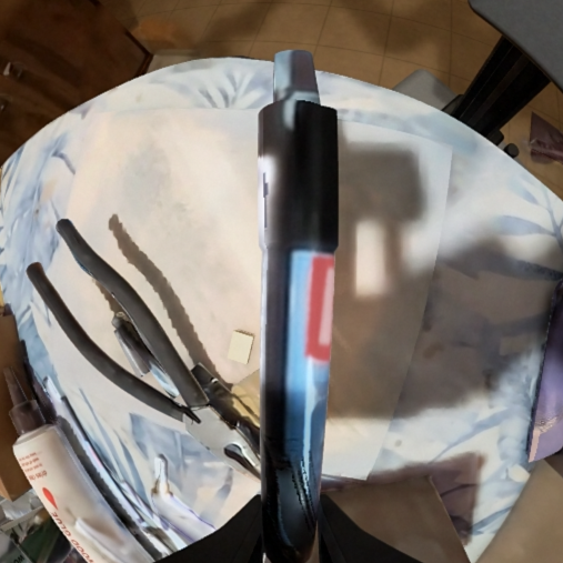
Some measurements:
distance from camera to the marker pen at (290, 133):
78 mm
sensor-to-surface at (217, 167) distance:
190 mm
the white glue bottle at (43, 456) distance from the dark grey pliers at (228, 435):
189 mm
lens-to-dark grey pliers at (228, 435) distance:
159 mm
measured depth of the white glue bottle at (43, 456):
183 mm
